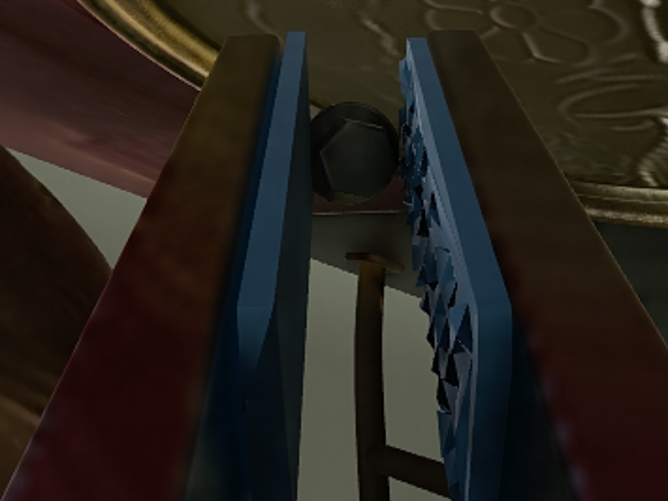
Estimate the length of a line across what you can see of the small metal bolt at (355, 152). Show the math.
True size ≈ 1.2 cm
Edges: (355, 101), (355, 202)
Apparent size = 202 - 101 = 101 px
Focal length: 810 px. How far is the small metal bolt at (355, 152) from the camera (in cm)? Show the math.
Depth = focal length * true size / apparent size = 810 * 1.2 / 101 = 9.6 cm
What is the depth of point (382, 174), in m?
0.09
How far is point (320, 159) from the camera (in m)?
0.09
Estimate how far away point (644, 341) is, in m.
0.04
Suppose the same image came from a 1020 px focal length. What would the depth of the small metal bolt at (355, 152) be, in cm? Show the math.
Depth = focal length * true size / apparent size = 1020 * 1.2 / 101 = 12.1 cm
